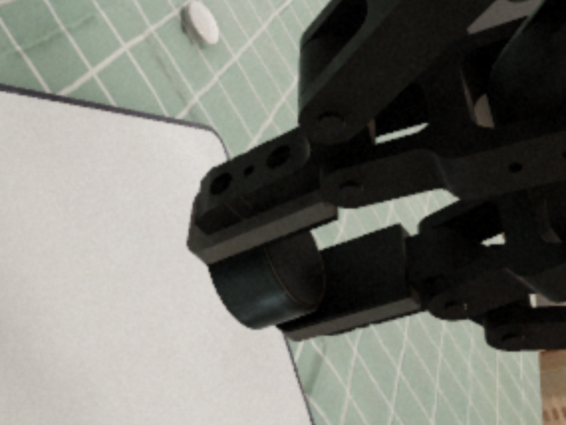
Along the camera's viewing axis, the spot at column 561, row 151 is 14 cm out.
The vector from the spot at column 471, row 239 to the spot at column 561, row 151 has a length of 6 cm.
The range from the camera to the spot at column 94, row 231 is 30 cm.
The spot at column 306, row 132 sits 14 cm from the camera.
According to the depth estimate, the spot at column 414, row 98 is 16 cm from the camera.
